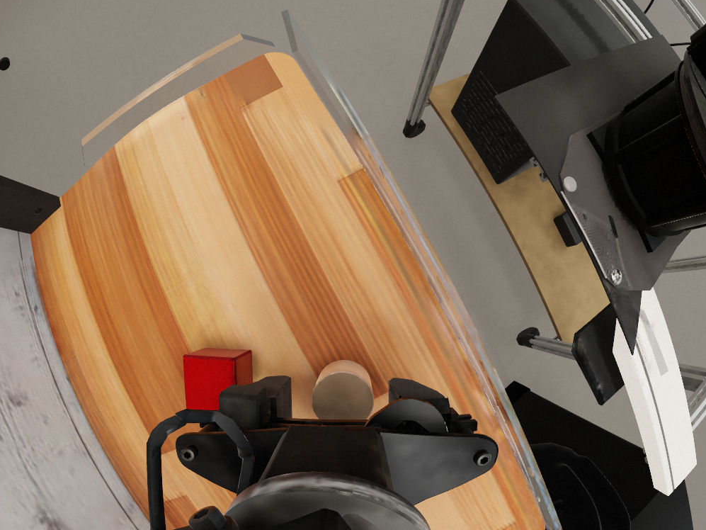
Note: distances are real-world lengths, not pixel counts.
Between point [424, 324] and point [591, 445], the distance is 414 mm.
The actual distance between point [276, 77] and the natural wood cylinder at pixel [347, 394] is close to 191 mm.
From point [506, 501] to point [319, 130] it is 262 mm.
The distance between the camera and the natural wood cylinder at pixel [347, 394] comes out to 153 mm.
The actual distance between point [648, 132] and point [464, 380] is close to 175 mm.
